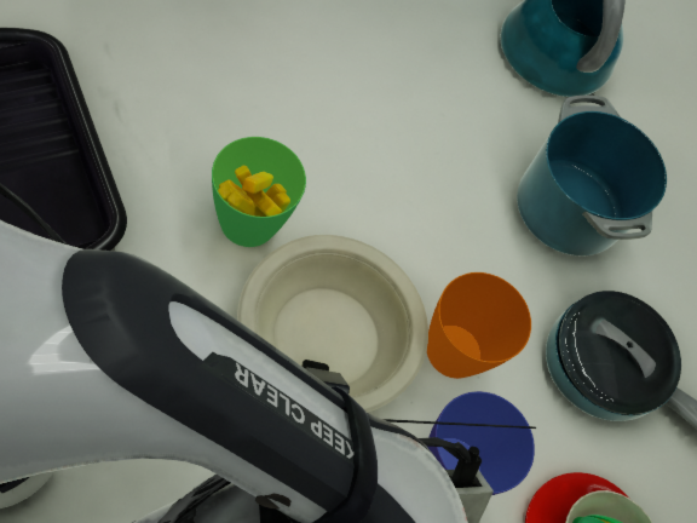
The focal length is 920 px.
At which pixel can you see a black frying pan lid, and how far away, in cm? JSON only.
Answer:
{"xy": [633, 337], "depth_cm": 80.9}

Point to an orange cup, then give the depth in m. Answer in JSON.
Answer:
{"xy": [487, 328], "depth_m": 0.804}

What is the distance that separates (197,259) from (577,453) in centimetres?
36.5

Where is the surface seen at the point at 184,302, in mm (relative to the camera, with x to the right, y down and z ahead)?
(-61, 15, 341)

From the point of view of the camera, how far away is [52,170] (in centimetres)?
80.2

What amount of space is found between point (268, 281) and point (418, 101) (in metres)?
0.274

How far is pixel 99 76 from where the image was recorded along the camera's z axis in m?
0.857

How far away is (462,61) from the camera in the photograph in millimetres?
959

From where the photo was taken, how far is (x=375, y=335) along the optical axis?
799 mm

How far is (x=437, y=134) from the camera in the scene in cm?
91.1

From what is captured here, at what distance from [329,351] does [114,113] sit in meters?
0.298

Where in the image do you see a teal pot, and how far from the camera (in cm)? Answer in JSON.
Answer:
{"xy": [562, 193], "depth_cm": 81.1}

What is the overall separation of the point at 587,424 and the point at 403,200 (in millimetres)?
259

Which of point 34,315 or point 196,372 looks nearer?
point 34,315

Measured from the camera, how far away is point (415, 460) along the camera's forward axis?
0.428 m

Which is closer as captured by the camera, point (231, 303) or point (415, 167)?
point (231, 303)

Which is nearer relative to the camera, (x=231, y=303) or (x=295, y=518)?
(x=295, y=518)

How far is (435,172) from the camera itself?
0.890 metres

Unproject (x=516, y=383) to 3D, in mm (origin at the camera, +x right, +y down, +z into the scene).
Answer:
(146, 106, 811)

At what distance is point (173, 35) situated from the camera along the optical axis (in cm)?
89.6
